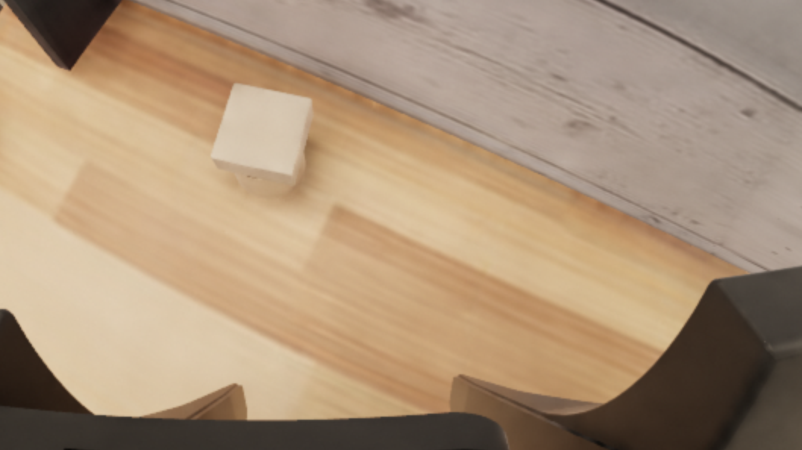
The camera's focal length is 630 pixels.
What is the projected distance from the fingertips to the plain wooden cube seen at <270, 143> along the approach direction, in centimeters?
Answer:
8.0
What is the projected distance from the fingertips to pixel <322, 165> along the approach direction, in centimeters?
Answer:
11.3
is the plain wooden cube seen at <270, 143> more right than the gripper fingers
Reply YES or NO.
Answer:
NO
